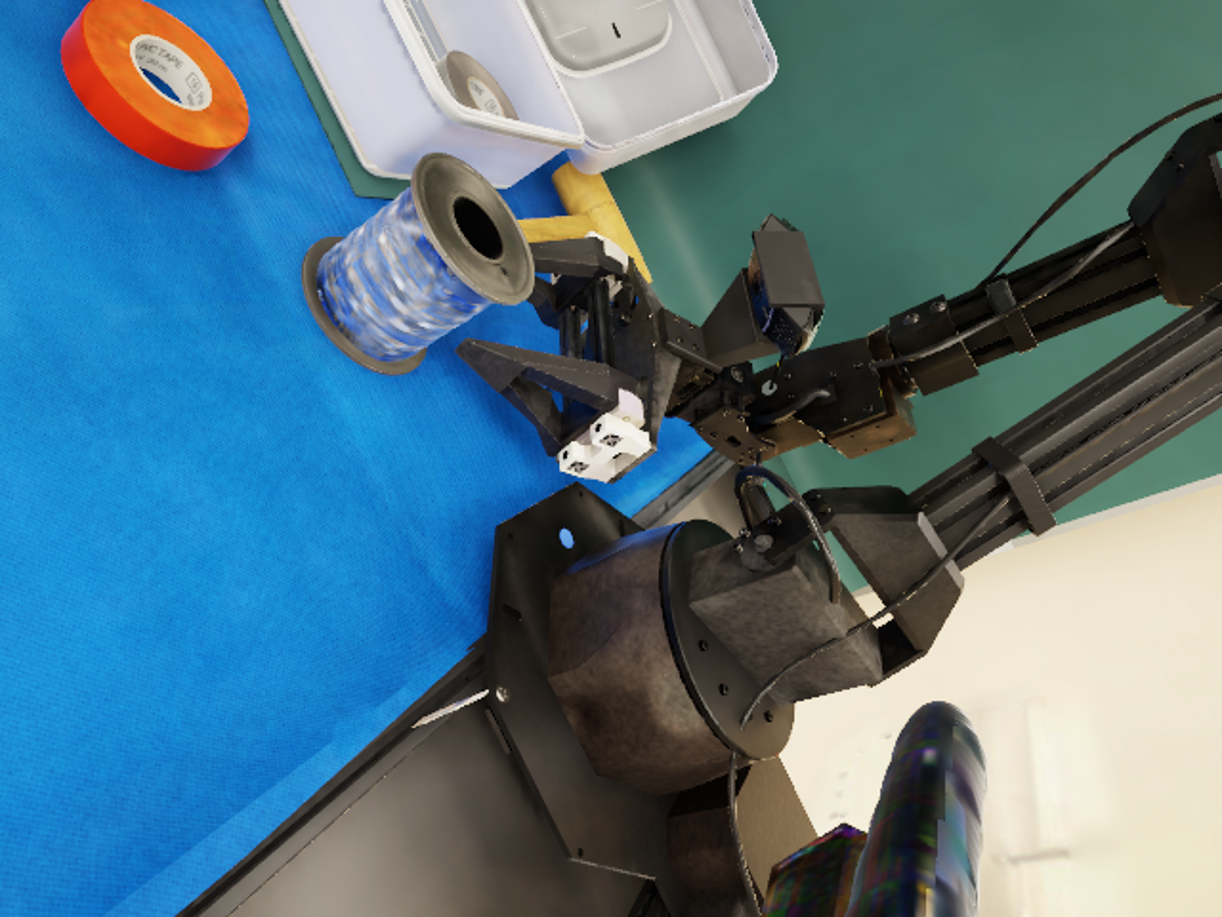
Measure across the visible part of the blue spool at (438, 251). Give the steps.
True span ≈ 11.4 cm
Endpoints: (321, 330), (507, 205)
Apparent span = √((507 − 321)² + (330 − 205)²) = 224 px
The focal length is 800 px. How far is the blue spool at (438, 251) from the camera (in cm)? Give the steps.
Distance from the camera = focal length × true span ÷ apparent span = 800 × 11.4 ÷ 224 = 40.7 cm
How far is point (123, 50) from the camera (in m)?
0.34
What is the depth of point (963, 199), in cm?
67.2
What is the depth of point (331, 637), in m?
0.33
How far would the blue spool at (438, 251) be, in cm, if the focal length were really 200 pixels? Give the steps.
Distance from the camera = focal length × true span ÷ apparent span = 200 × 11.4 ÷ 224 = 10.2 cm
